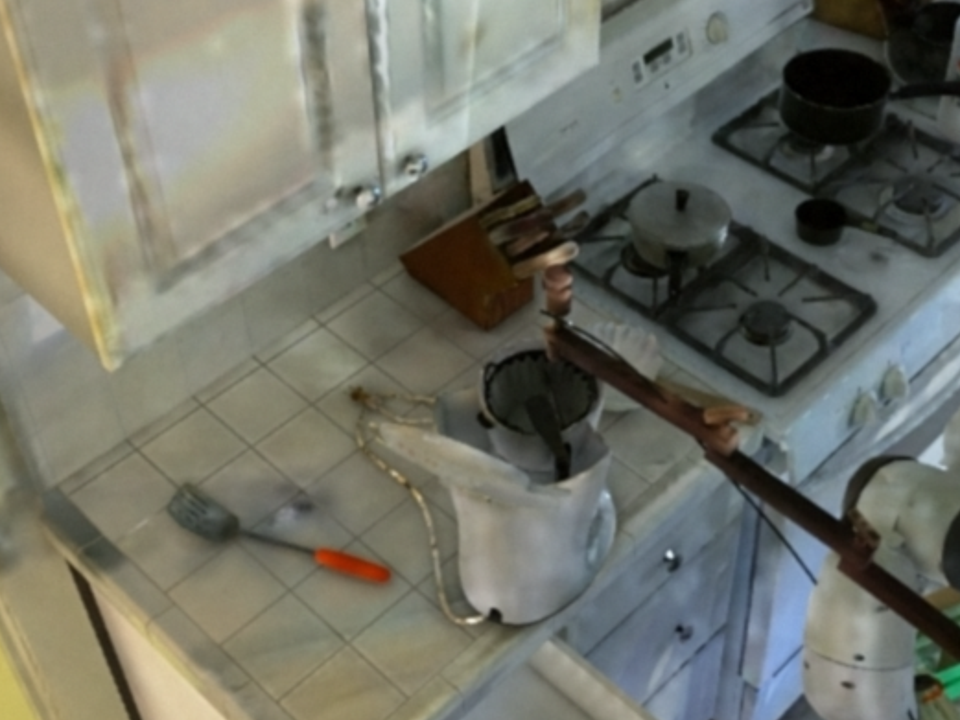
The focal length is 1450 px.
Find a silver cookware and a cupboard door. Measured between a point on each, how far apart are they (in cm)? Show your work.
Silver cookware: pixel (690, 223), depth ≈ 221.0 cm
Cupboard door: pixel (244, 105), depth ≈ 143.2 cm
Gap across the image ≈ 52.5 cm
Depth gap = 221.0 - 143.2 = 77.8 cm
Distance = sqrt(gap across the image^2 + depth gap^2) = sqrt(52.5^2 + 77.8^2) = 93.9 cm
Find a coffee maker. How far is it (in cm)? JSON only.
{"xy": [551, 555], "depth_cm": 171.3}
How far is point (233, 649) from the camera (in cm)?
178.3
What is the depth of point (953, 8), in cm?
258.9
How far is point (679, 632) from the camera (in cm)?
224.0
